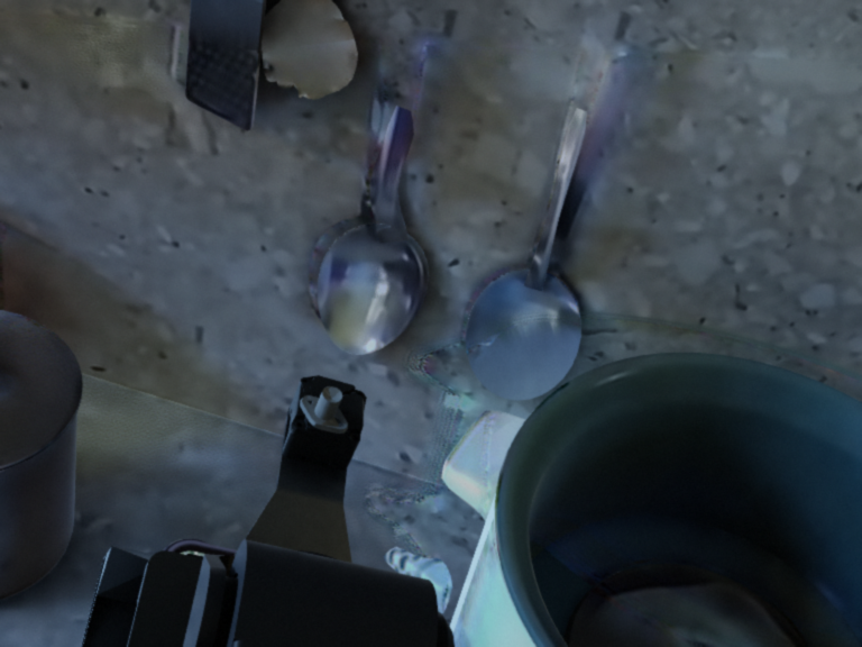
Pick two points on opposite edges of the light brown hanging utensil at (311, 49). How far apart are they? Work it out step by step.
Actual size ≈ 4.8 cm
Opposite edges: (261, 49), (356, 49)
Size in the image = 356 - 261 = 95 px
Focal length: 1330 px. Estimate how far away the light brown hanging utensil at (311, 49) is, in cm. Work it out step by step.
Distance = focal length · actual size / size in the image = 1330 · 4.8 / 95 = 67.2 cm
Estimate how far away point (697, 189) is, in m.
0.68
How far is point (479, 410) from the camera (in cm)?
82.1
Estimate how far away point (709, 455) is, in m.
0.74
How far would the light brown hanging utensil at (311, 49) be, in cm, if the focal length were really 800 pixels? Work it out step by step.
Distance = focal length · actual size / size in the image = 800 · 4.8 / 95 = 40.4 cm
